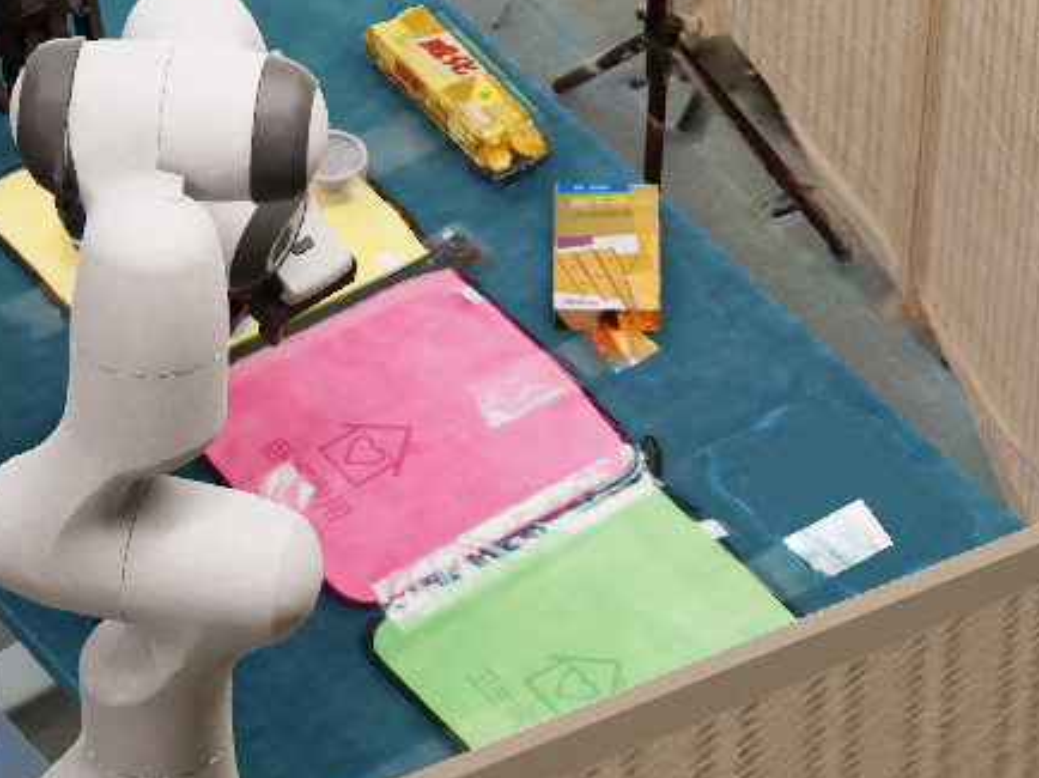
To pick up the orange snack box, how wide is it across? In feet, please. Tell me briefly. The orange snack box: about 0.3 feet.
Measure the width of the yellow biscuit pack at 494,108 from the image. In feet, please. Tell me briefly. Around 0.2 feet, I'd say.
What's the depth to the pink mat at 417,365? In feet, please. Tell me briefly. Its depth is about 15.2 feet.
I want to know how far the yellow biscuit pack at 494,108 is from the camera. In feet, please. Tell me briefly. About 15.8 feet.
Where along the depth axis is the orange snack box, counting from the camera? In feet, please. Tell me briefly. Around 15.5 feet.
